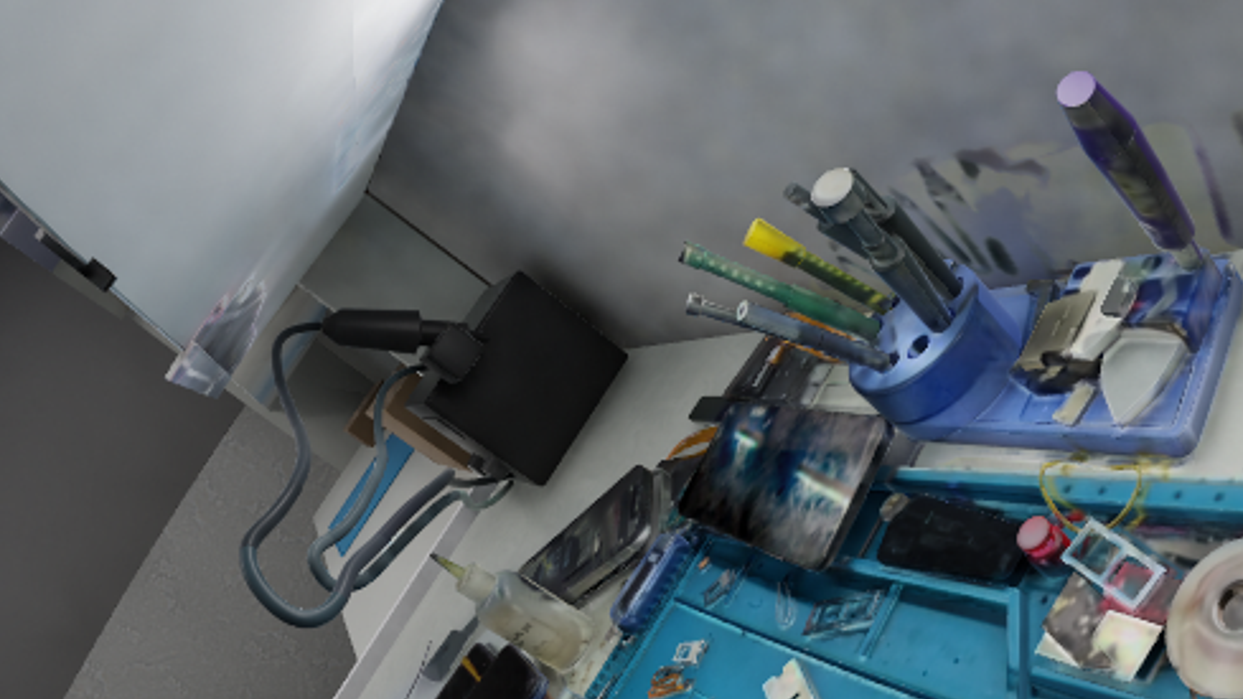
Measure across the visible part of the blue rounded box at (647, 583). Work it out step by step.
Real size ≈ 7.2 cm
Opposite edges: (608, 643), (679, 536)
Size in pixels = sqrt((679 - 608)^2 + (643 - 536)^2) = 128 px
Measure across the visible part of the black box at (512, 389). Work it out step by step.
Real size ≈ 16.4 cm
Opposite edges: (468, 452), (569, 310)
Size in pixels = sqrt((569 - 468)^2 + (452 - 310)^2) = 174 px
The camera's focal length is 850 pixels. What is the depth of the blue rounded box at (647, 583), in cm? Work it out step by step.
Depth = focal length * real size / size in pixels = 850 * 7.2 / 128 = 47.8 cm
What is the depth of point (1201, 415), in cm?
23.1
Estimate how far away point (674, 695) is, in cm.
40.1
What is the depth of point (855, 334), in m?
0.362
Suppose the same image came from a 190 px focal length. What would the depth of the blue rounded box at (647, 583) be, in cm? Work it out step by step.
Depth = focal length * real size / size in pixels = 190 * 7.2 / 128 = 10.7 cm
